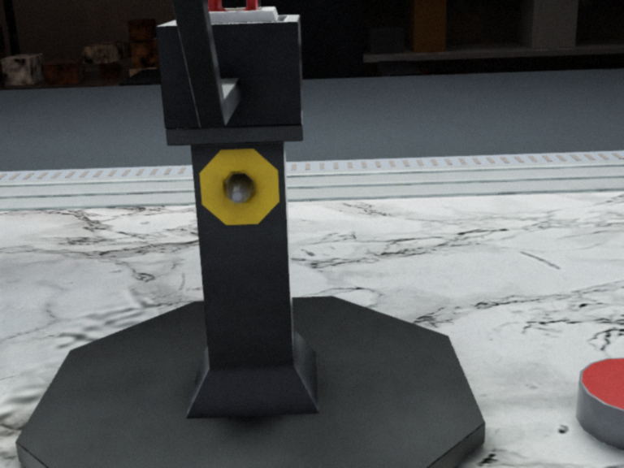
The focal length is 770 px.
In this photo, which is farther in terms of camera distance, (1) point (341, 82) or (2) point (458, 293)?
(1) point (341, 82)

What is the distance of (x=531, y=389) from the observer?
0.915 ft

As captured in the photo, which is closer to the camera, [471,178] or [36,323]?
[36,323]

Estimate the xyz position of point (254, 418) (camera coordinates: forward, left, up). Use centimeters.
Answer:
(25.1, 1.9, -6.1)

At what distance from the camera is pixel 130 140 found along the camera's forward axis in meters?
0.747

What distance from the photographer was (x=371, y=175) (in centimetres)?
58.5

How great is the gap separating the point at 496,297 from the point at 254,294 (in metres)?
0.152

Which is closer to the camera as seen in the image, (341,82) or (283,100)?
(283,100)

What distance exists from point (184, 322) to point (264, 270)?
0.300ft

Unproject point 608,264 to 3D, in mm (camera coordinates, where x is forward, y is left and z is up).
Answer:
(392, -152, -16)

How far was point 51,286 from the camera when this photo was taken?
0.389m

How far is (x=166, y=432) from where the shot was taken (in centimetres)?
24.5

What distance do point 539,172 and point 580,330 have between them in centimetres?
27.5

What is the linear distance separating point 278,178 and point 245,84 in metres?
0.031

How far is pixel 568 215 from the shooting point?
471 millimetres

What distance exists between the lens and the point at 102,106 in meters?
0.923

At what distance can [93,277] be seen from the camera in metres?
0.398
